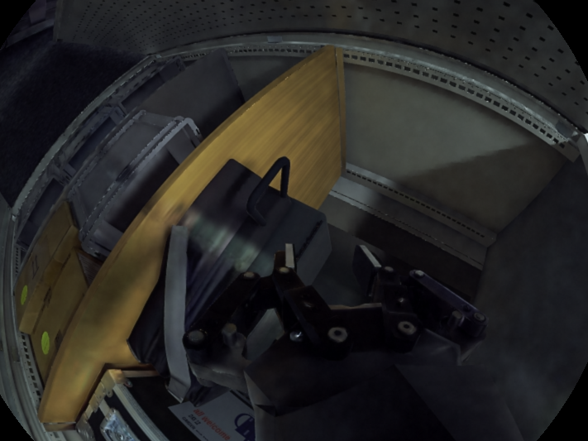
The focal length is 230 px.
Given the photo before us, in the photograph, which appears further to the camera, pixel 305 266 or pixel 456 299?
pixel 305 266

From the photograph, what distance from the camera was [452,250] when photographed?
2.546ft

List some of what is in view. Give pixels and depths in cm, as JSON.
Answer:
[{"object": "cardboard box", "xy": [63, 234], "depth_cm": 38.3}]

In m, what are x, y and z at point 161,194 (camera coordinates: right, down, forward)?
(-0.209, -0.042, 0.320)

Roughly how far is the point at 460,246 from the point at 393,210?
1.096 ft

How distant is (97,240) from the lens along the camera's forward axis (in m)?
0.42

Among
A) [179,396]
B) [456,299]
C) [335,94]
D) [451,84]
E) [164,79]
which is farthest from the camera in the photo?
[164,79]

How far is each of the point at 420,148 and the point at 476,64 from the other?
36.7 cm

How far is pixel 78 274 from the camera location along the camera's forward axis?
35.6 centimetres

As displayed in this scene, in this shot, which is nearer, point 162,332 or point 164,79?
point 162,332

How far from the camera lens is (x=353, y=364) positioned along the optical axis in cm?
6.4

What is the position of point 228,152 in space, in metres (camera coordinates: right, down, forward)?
(-0.120, -0.126, 0.401)

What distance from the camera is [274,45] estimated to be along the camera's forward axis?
60.7cm

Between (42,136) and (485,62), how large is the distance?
1.79 m

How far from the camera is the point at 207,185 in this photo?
38.9cm

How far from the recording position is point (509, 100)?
323mm

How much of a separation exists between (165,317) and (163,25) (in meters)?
0.92

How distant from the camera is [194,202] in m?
0.38
